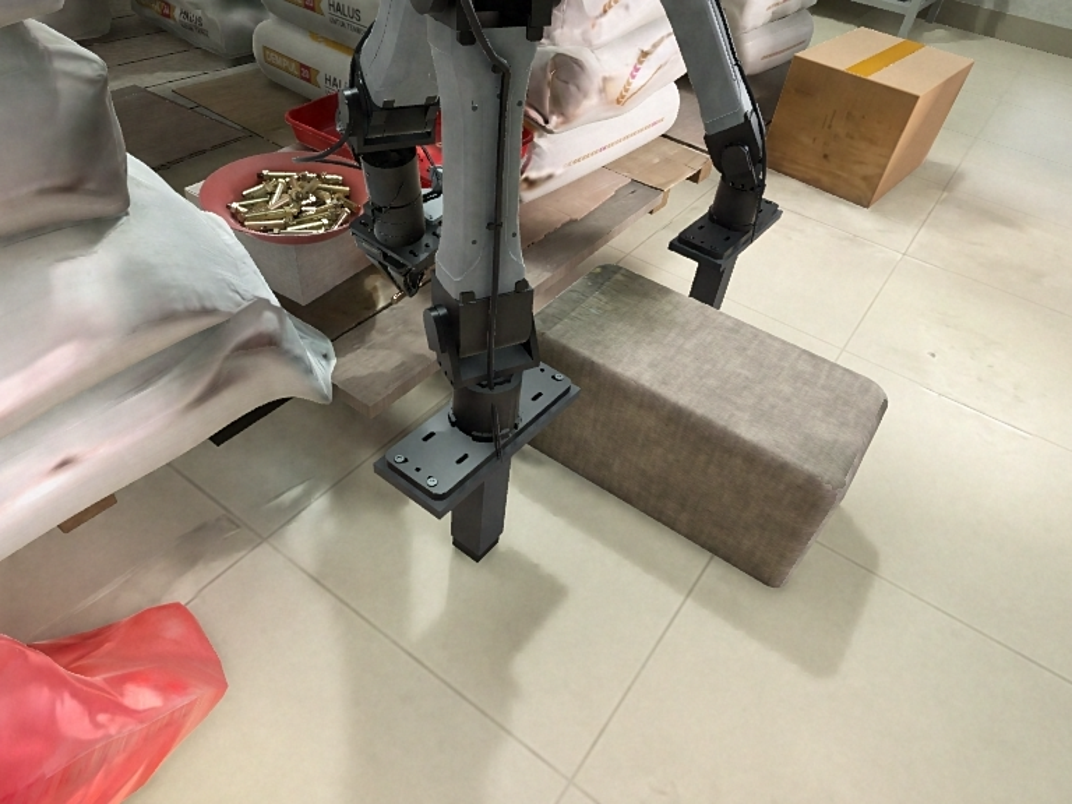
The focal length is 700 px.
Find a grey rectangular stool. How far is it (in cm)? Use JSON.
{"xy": [778, 450], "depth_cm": 70.2}
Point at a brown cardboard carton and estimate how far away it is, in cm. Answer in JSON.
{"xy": [885, 101], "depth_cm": 141.0}
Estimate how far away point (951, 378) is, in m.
1.121
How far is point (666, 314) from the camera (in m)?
0.852
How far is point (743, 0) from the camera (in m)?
1.495
